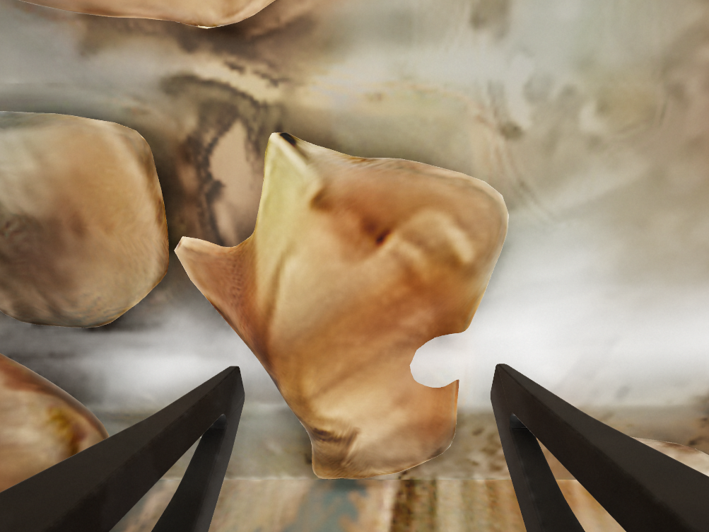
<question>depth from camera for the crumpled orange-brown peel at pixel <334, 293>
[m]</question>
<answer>0.083 m</answer>
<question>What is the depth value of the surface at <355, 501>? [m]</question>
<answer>0.136 m</answer>
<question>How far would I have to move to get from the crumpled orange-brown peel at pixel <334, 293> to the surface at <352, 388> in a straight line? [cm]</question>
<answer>4.6 cm</answer>
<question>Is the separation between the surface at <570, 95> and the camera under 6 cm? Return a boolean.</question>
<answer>false</answer>
